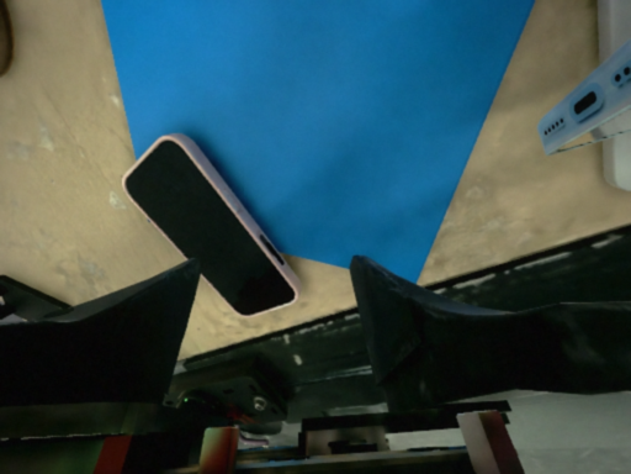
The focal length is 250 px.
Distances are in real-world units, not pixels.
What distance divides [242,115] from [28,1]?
0.153 m

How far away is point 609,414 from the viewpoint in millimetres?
190

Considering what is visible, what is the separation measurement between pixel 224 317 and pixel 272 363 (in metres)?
0.071

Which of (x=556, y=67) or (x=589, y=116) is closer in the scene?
(x=589, y=116)

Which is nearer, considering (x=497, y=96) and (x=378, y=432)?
(x=378, y=432)

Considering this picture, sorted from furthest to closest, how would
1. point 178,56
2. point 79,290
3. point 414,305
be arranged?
1. point 79,290
2. point 178,56
3. point 414,305

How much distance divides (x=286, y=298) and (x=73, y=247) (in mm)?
241

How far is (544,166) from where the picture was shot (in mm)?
134

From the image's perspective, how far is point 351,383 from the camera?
0.808 feet

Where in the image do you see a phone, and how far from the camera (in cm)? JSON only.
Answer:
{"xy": [185, 194], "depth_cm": 17.7}

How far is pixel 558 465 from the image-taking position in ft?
0.754

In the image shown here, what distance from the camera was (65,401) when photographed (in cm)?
6.3

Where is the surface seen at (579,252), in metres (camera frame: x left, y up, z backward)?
(-0.154, -0.009, -0.146)

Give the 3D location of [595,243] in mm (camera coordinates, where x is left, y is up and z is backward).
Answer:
(-161, -4, -144)

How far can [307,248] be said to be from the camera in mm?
193

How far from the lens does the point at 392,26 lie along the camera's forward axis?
12.2cm

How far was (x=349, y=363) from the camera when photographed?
0.238 meters

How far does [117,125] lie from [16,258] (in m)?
0.264
